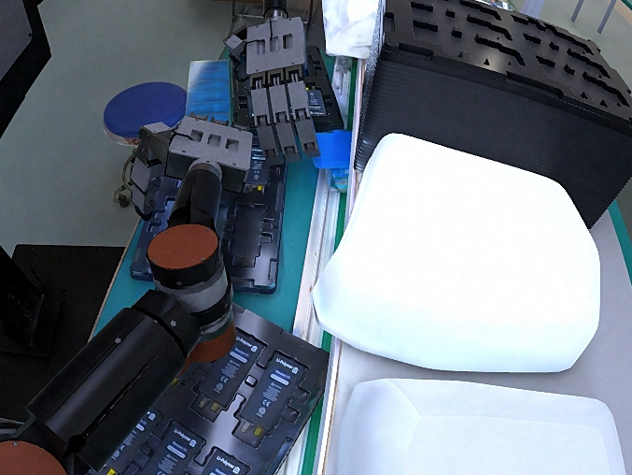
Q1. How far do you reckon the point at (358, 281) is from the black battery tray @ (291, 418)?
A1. 10.7 inches

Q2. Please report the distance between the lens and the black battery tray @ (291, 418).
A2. 19.2 inches

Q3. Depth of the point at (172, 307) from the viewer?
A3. 13.2 inches

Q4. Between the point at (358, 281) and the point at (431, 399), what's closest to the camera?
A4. the point at (431, 399)

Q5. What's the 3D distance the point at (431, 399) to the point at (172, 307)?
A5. 8.6 inches

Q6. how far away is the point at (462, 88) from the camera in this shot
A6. 14.6 inches

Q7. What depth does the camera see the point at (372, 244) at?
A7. 12.1 inches

